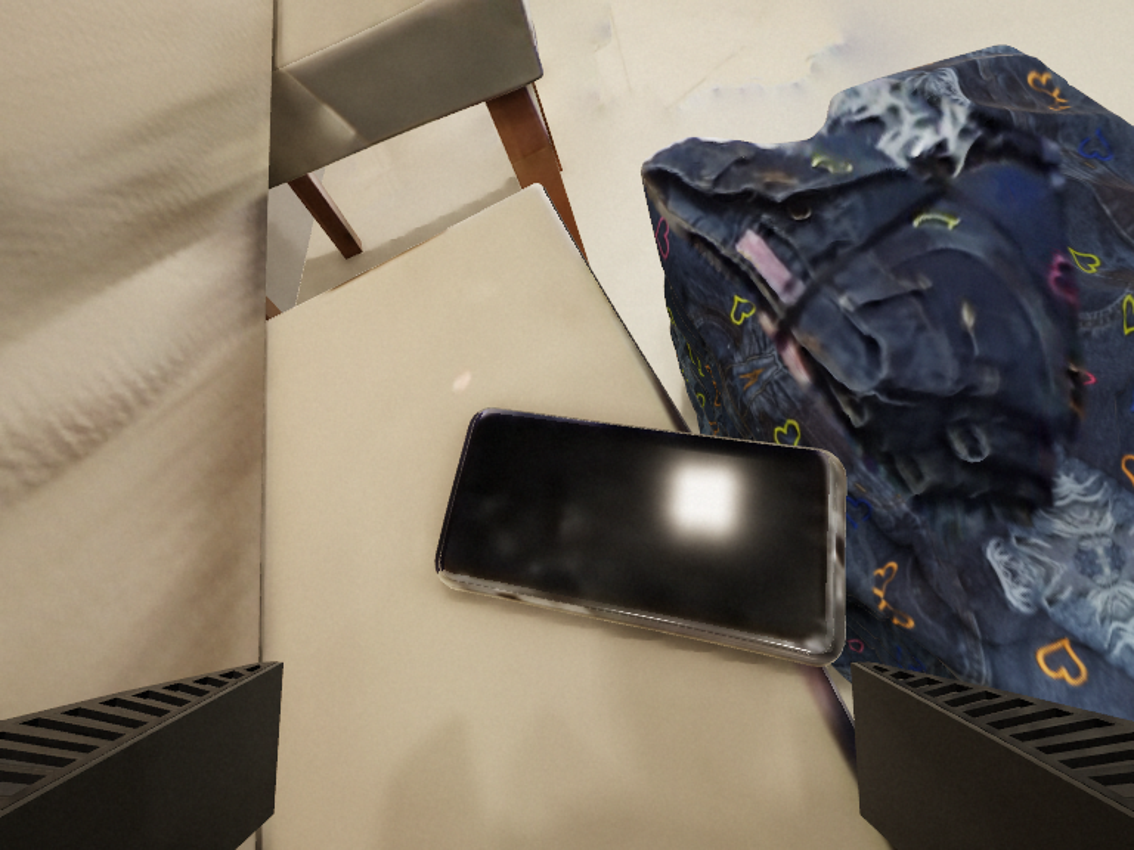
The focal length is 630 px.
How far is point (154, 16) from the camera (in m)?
0.47
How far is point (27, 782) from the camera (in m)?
0.07
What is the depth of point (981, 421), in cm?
42.2
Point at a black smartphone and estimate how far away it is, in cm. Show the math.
Pixel: (557, 503)
Edges: (453, 479), (844, 563)
Apparent span = √((844 - 453)² + (563 - 479)²) = 400 px
Physical span ≈ 15.5 cm
Distance = focal length × physical span / apparent span = 630 × 15.5 / 400 = 24.4 cm
